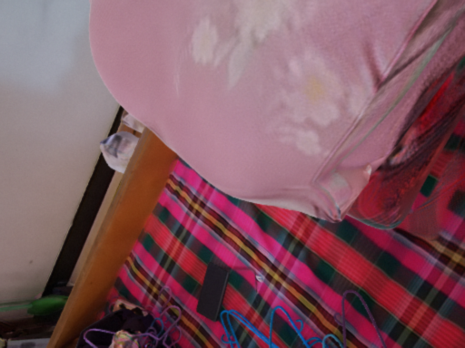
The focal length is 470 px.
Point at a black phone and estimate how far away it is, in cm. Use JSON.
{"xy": [207, 307], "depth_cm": 125.4}
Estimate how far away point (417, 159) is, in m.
0.818
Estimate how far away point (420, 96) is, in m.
0.706
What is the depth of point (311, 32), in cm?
61.1
